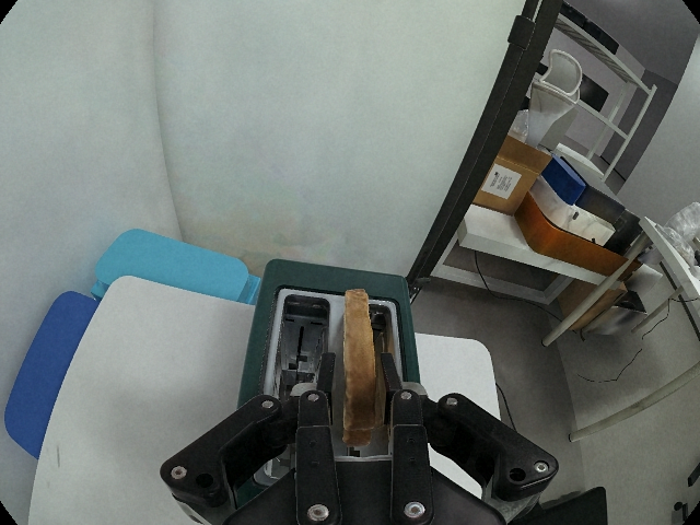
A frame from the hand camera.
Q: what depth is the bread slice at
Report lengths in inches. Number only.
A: 6
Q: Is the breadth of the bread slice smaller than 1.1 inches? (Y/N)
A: Y.
